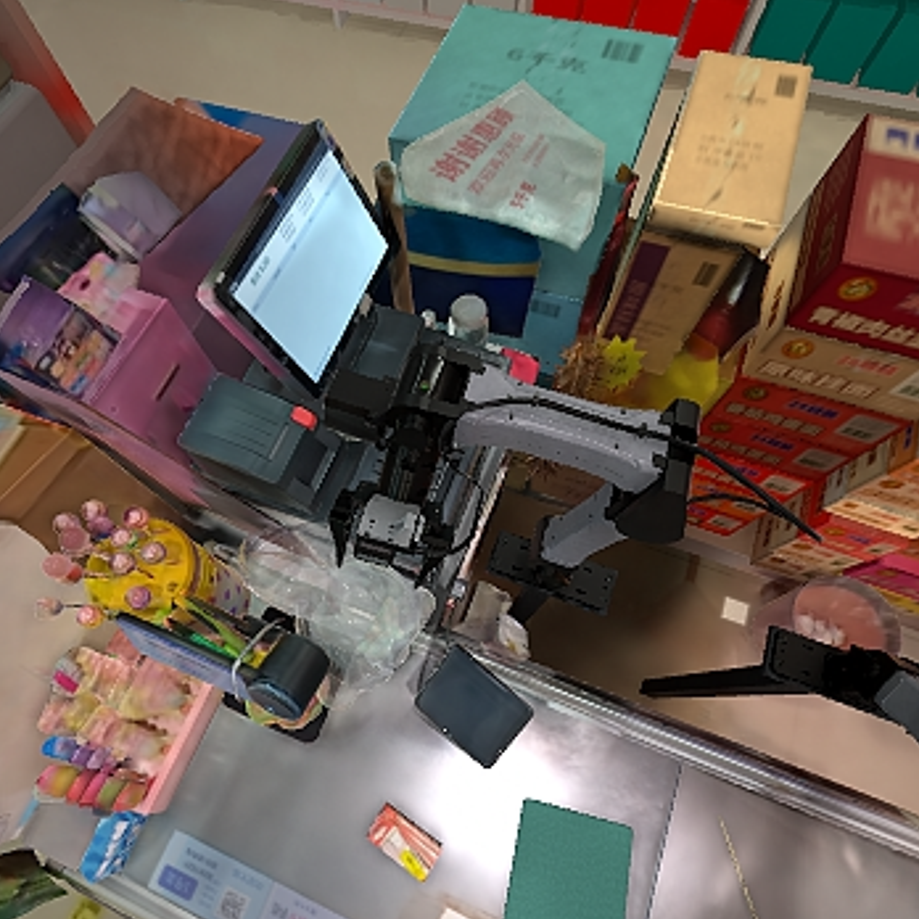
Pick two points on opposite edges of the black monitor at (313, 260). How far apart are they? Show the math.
Actual span ≈ 21.3 cm
Endpoints: (244, 216), (372, 299)
Span in the image = √((372 - 244)² + (299 - 216)²) = 153 px
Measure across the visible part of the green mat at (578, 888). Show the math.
Actual span ≈ 15.9 cm
Endpoints: (509, 877), (625, 896)
Span in the image = √((625 - 509)² + (896 - 877)²) = 118 px
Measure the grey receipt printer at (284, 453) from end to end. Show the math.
Actual span ≈ 21.2 cm
Endpoints: (192, 413), (335, 476)
Span in the image = √((335 - 192)² + (476 - 413)²) = 156 px
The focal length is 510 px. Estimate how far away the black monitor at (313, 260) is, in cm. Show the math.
Distance from the camera = focal length × actual span / span in the image = 510 × 21.3 / 153 = 71.0 cm
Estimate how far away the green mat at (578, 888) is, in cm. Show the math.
Distance from the camera = focal length × actual span / span in the image = 510 × 15.9 / 118 = 68.7 cm
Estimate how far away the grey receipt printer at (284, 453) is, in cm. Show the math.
Distance from the camera = focal length × actual span / span in the image = 510 × 21.2 / 156 = 69.3 cm
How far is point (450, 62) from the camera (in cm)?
81.1
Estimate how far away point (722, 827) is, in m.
0.748
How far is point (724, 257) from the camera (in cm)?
73.0
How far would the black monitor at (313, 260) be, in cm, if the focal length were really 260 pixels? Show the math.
Distance from the camera = focal length × actual span / span in the image = 260 × 21.3 / 153 = 36.2 cm
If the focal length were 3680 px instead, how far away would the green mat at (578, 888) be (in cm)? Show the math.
Distance from the camera = focal length × actual span / span in the image = 3680 × 15.9 / 118 = 495.9 cm
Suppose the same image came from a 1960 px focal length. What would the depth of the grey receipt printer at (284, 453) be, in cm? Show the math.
Distance from the camera = focal length × actual span / span in the image = 1960 × 21.2 / 156 = 266.4 cm
